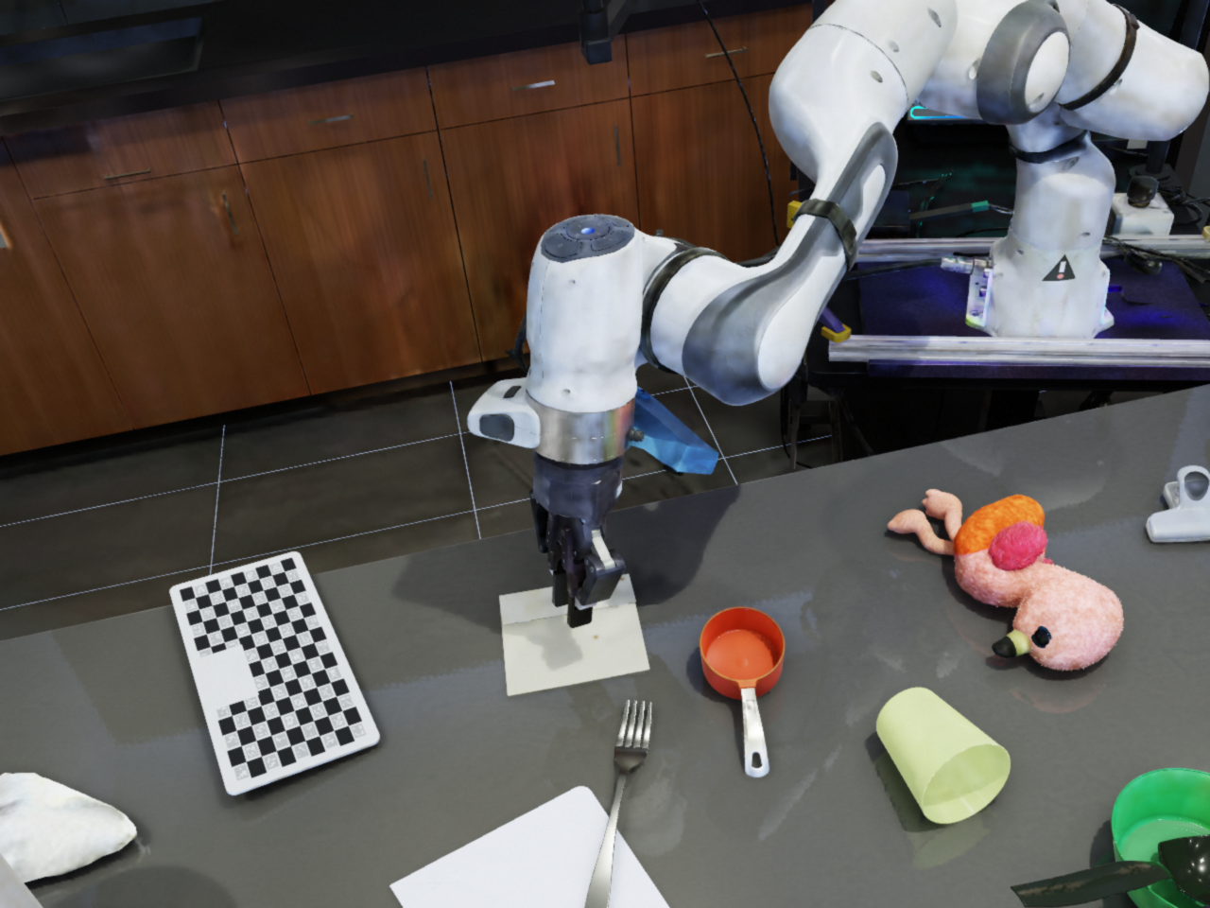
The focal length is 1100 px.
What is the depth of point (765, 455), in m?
2.630
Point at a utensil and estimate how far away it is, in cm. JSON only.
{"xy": [1089, 884], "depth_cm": 72.1}
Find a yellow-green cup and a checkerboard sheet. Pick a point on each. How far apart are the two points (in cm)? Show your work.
Yellow-green cup: pixel (919, 747), depth ≈ 82.7 cm
Checkerboard sheet: pixel (263, 614), depth ≈ 105.9 cm
Gap in the image plane ≈ 56.7 cm
Depth gap = 105.9 - 82.7 = 23.2 cm
Straight-line distance = √(gap in the image plane² + depth gap²) = √(56.7² + 23.2²) = 61.3 cm
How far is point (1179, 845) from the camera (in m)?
0.799
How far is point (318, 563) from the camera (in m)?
2.476
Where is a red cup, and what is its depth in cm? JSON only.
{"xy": [727, 659], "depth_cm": 97.3}
